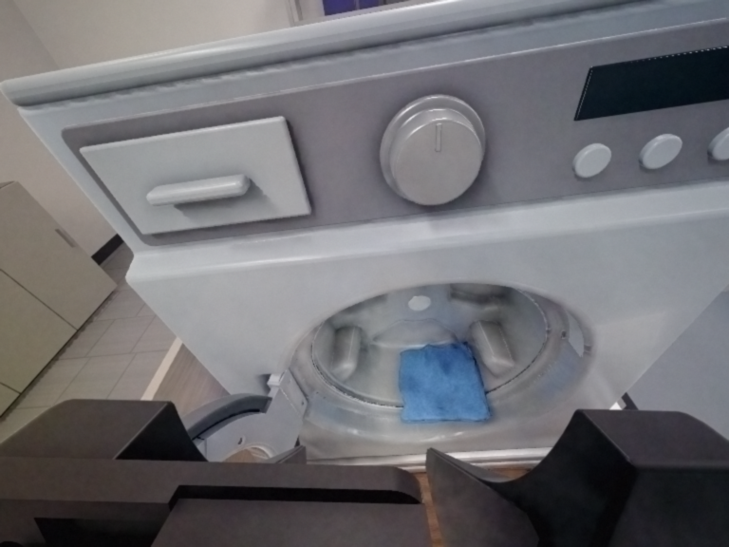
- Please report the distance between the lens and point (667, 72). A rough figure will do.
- Roughly 12 centimeters from the viewpoint.
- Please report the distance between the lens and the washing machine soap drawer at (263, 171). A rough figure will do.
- Roughly 15 centimeters from the viewpoint.
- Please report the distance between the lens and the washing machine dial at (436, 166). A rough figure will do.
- Roughly 13 centimeters from the viewpoint.
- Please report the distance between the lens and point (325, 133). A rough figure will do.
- Roughly 14 centimeters from the viewpoint.
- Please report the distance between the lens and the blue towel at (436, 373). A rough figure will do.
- Roughly 37 centimeters from the viewpoint.
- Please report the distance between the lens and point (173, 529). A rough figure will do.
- Roughly 3 centimeters from the viewpoint.
